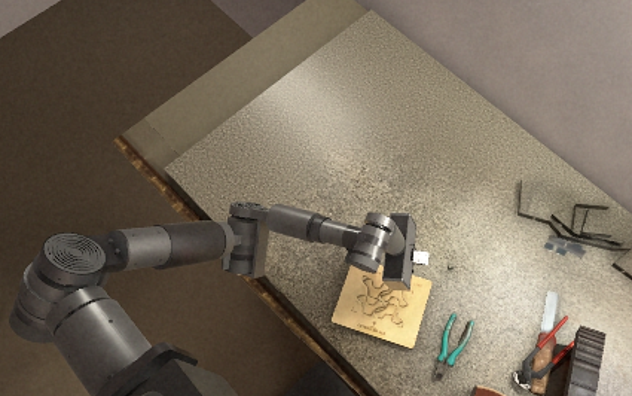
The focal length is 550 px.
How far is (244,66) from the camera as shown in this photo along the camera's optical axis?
1.724 m

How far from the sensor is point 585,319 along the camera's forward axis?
1.279 metres

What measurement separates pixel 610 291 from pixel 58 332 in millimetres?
1187

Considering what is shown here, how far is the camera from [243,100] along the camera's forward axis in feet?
5.492

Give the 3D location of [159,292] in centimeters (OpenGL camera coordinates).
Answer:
(-66.0, -40.0, -244.0)

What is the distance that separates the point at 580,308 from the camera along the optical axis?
1.290 m

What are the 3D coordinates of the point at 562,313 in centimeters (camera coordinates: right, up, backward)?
(60.1, -28.2, -129.1)

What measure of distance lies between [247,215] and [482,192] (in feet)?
2.135

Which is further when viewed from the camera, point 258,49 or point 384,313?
point 258,49

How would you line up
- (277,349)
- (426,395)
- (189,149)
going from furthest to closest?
(277,349) → (189,149) → (426,395)

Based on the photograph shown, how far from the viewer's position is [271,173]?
153.3cm

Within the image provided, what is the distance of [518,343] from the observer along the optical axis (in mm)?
1278

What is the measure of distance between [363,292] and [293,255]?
0.687ft

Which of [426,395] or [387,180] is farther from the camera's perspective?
[387,180]

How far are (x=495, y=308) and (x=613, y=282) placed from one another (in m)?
0.306

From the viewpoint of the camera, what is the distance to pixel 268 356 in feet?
7.471

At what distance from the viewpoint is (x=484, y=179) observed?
1452 mm
